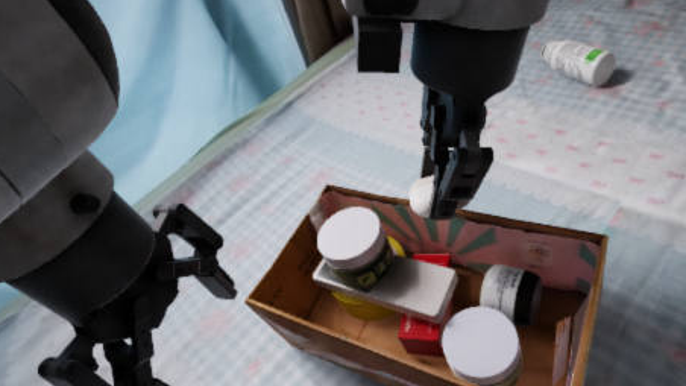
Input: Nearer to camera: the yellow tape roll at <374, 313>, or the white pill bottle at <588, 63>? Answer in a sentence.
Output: The nearer one is the yellow tape roll.
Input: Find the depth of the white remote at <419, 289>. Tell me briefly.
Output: Depth: 16.3 inches.
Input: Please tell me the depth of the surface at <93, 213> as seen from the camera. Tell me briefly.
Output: 9.6 inches or so.
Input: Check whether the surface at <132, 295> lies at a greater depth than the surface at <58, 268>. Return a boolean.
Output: true
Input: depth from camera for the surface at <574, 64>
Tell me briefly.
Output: 24.3 inches or so.
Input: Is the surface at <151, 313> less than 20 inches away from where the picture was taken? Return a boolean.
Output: true
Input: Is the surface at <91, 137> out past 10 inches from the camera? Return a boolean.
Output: false
